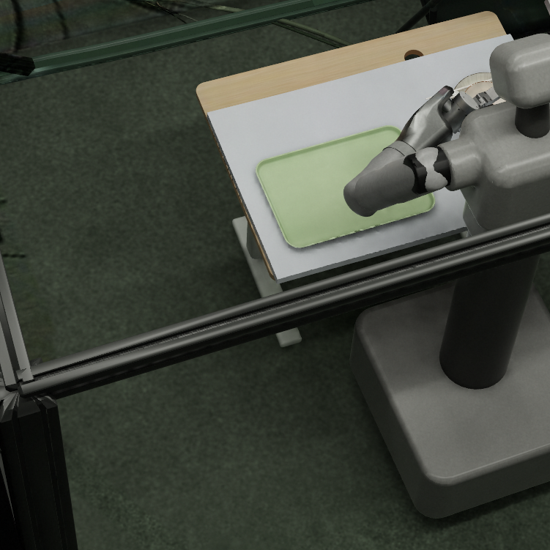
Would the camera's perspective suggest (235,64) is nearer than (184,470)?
No

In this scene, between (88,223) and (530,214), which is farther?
(88,223)

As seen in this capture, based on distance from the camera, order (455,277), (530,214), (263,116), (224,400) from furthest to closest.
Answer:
(224,400)
(263,116)
(530,214)
(455,277)

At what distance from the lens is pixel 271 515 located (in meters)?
4.736

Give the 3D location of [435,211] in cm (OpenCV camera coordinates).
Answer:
(37.6, -14.9, 447.5)

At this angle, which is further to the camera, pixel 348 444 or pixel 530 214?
pixel 348 444

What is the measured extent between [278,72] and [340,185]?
1.247ft

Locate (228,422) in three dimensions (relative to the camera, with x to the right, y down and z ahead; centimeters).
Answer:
(-12.0, 37.7, 487.1)

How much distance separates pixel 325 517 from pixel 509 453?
505 millimetres

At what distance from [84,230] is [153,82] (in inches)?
21.07

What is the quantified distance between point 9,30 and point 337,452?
1637 millimetres

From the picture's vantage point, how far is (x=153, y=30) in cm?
554.3

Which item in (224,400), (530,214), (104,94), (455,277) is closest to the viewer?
(455,277)

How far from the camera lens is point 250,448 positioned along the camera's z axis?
4.834 meters

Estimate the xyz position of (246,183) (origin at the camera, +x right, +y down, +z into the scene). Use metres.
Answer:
(-0.067, -0.215, 4.494)

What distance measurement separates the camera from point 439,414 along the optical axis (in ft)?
15.079

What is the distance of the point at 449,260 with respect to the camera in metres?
2.671

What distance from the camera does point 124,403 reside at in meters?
4.892

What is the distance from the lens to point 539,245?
2704 mm

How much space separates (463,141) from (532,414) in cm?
97.7

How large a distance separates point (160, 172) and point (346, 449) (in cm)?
98.3

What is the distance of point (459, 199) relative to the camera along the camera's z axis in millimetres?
4495

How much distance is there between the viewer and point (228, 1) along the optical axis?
5608 millimetres
